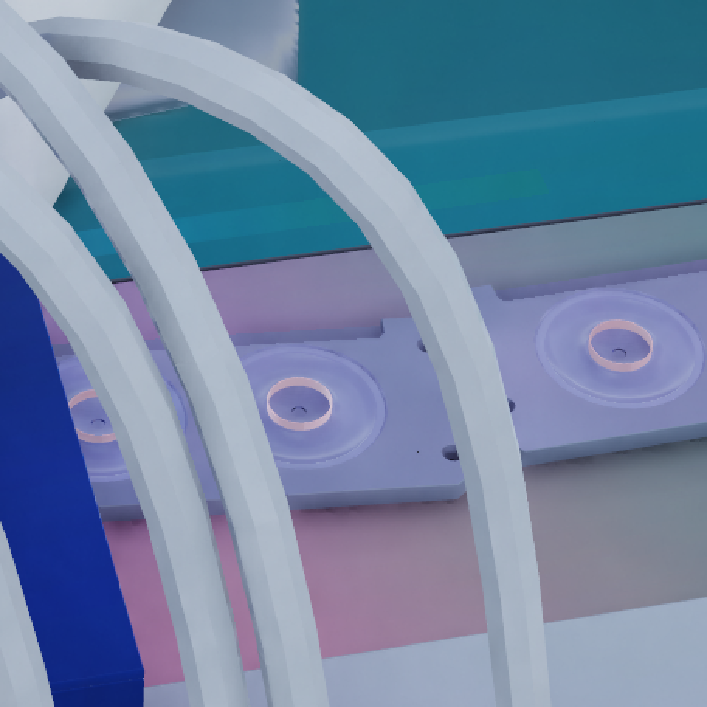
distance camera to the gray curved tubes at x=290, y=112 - 71 cm
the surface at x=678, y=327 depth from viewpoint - 105 cm
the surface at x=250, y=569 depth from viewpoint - 77 cm
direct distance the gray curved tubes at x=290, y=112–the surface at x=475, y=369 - 8 cm
